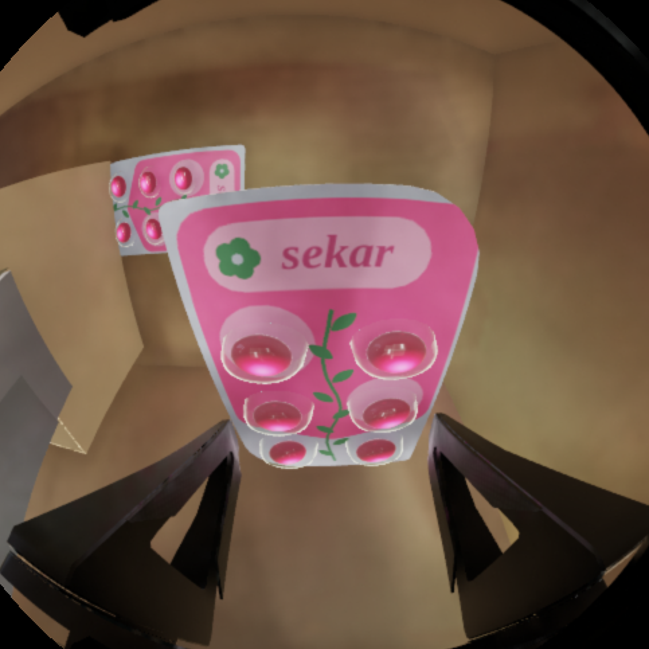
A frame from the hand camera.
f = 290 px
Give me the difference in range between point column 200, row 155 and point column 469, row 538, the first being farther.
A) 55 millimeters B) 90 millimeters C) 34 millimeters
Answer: B
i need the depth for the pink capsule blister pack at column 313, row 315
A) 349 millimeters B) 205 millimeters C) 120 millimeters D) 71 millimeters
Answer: D
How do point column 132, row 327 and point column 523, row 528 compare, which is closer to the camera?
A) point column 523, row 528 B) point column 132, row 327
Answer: A
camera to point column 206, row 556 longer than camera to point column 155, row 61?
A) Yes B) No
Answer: B
